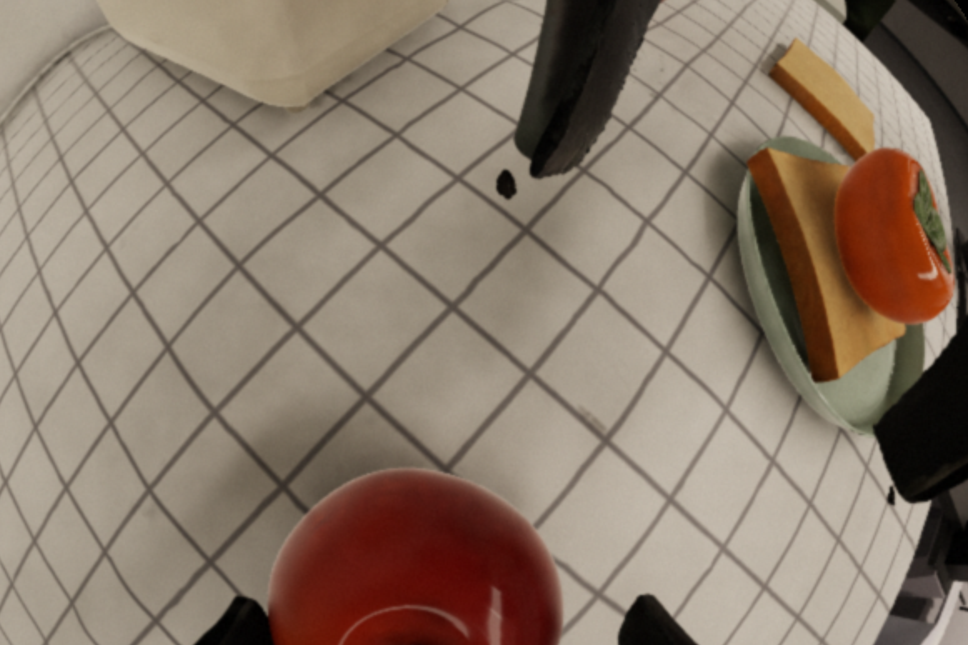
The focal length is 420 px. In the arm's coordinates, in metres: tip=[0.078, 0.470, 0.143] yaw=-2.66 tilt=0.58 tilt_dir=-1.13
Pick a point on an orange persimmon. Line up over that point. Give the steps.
Orange persimmon: pixel (880, 234)
Where the gripper would land: (442, 580)
Gap right in the picture ≈ 0.184 m
Gap up in the picture ≈ 0.119 m
Picture right, in the arm's axes = (cos(yaw), sin(yaw)) = (cos(-2.66), sin(-2.66)) = (-0.886, -0.463)
Picture up, in the arm's axes = (-sin(yaw), cos(yaw)) = (0.463, -0.886)
Move = gap right × picture right + gap up × picture up = 0.184 × (-0.886, -0.463) + 0.119 × (0.463, -0.886) = (-0.108, -0.191) m
New position = tip + move = (0.078, 0.470) + (-0.108, -0.191) = (-0.030, 0.279) m
Distance to move = √((-0.108)² + (-0.191)²) = 0.219 m
Lined up to begin with (within 0.02 m)? 0.219 ≥ 0.02, so no
